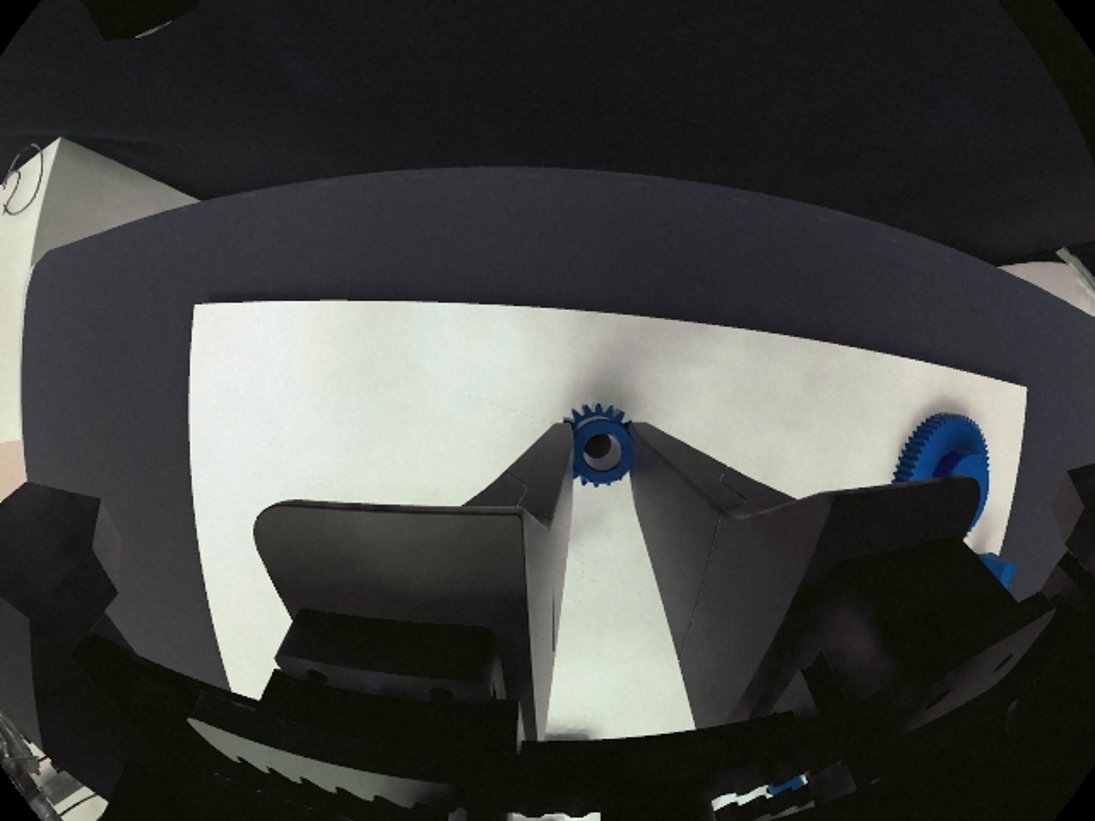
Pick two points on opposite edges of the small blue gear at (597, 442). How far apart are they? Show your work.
True span ≈ 2.2 cm
Endpoints: (597, 402), (597, 487)
Span in the image = 487 - 402 = 85 px
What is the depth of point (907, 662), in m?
0.026
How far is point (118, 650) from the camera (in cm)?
3.9
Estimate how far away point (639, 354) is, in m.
0.136
